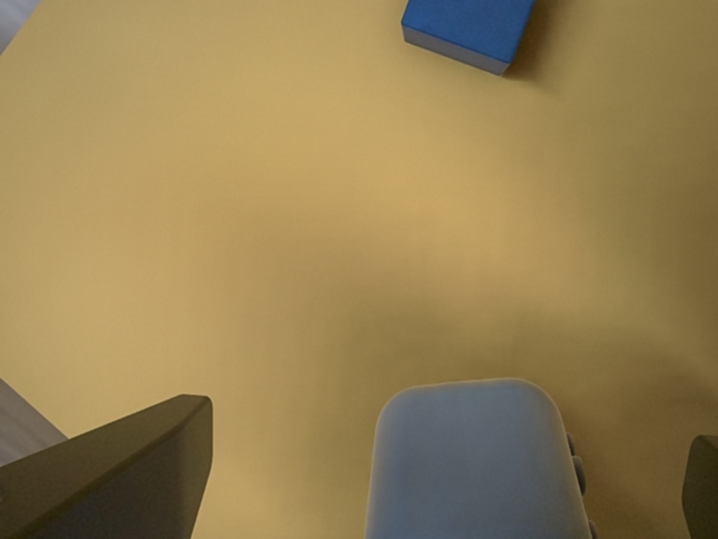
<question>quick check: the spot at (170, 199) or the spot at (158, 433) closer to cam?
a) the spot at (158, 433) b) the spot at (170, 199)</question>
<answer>a)</answer>
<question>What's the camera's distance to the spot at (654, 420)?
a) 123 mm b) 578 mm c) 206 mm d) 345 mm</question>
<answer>c)</answer>
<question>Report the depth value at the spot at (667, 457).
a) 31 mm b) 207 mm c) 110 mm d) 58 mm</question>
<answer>b)</answer>
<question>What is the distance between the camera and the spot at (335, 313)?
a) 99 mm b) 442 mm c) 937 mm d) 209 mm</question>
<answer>d)</answer>
